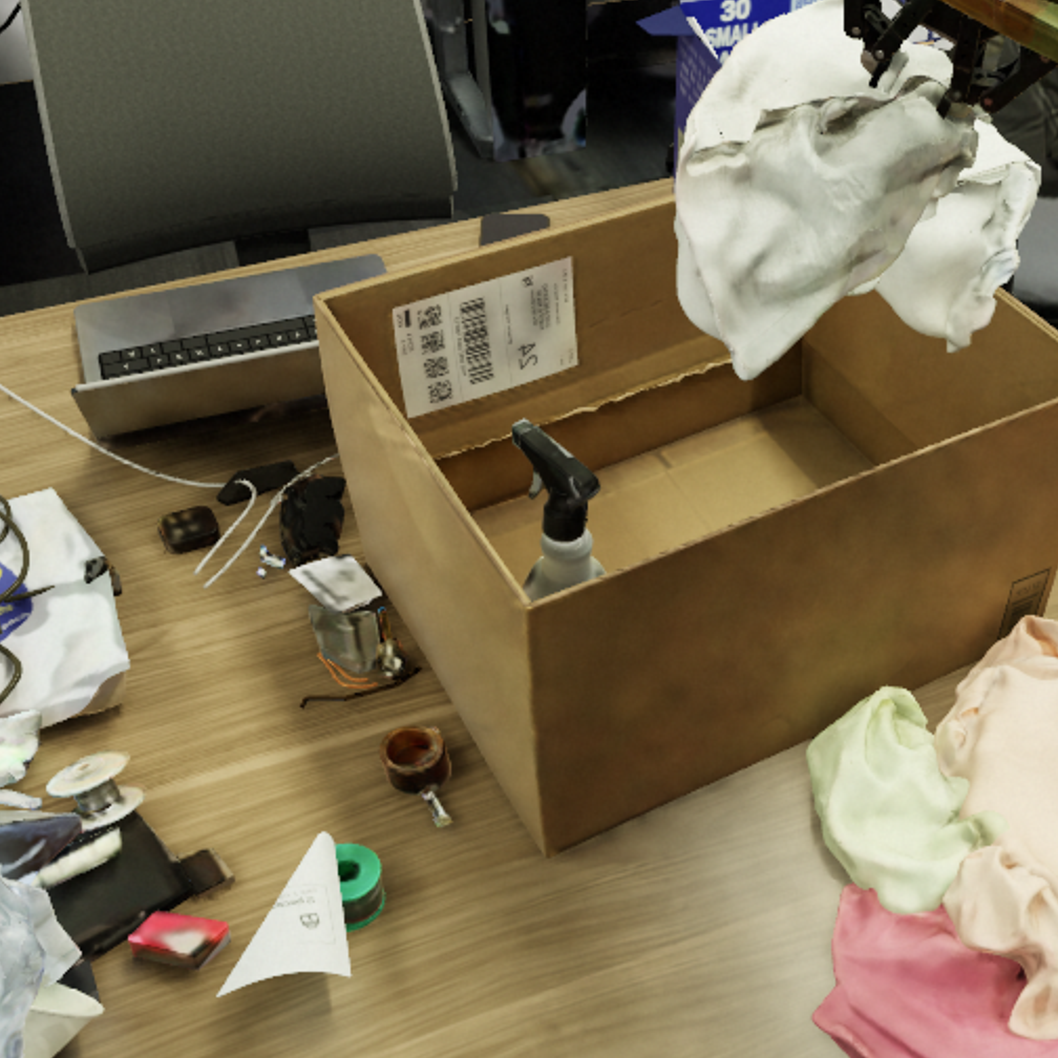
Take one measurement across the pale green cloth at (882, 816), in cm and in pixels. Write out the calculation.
Physical size: about 9.6 cm
Edge pixels: (833, 853), (940, 773)
Apparent size = sqrt((940 - 833)^2 + (853 - 773)^2) = 134 px
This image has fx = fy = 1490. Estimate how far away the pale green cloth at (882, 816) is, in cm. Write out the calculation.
Distance = focal length * physical size / apparent size = 1490 * 9.6 / 134 = 106.7 cm
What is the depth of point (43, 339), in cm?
148.2
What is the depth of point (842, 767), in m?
1.08
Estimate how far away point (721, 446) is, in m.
1.38
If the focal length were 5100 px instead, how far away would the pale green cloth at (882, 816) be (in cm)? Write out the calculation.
Distance = focal length * physical size / apparent size = 5100 * 9.6 / 134 = 365.4 cm
